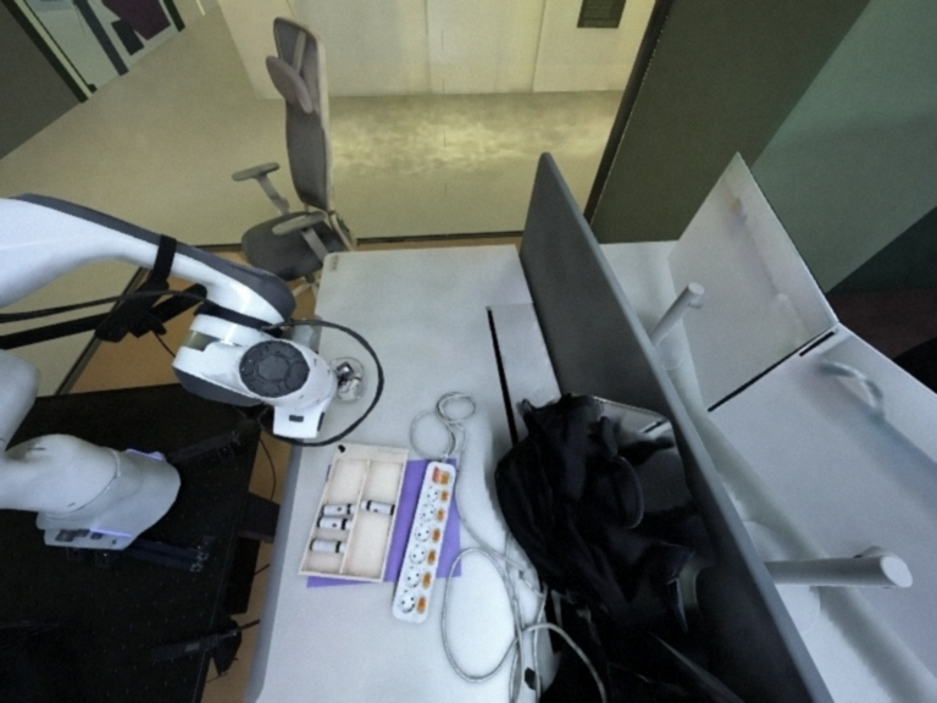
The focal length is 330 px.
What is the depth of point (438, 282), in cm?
125.5
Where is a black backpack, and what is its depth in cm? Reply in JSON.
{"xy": [610, 479], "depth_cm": 51.9}
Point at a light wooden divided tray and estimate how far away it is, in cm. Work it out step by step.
Pixel: (382, 470)
Opposite edges: (318, 505), (395, 519)
Size in the image = sqrt((395 - 318)**2 + (519 - 505)**2) = 78 px
Physical size ~ 18.3 cm
Depth = focal length * physical size / size in the image = 330 * 18.3 / 78 = 77.4 cm
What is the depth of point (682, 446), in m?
0.53
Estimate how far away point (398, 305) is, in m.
1.18
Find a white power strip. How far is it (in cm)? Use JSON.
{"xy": [432, 498], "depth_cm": 80.3}
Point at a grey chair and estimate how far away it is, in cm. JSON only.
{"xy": [304, 90], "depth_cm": 127.0}
